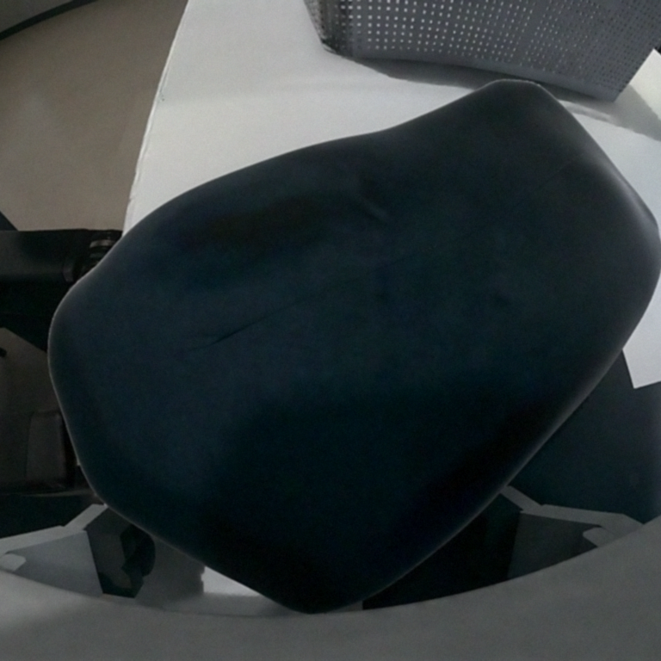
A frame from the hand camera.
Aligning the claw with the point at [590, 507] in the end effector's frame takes 10 cm right and 1 cm down.
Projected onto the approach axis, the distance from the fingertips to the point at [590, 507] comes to 1 cm.
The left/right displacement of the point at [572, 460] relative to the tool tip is 9 cm right.
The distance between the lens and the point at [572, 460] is 10 cm.
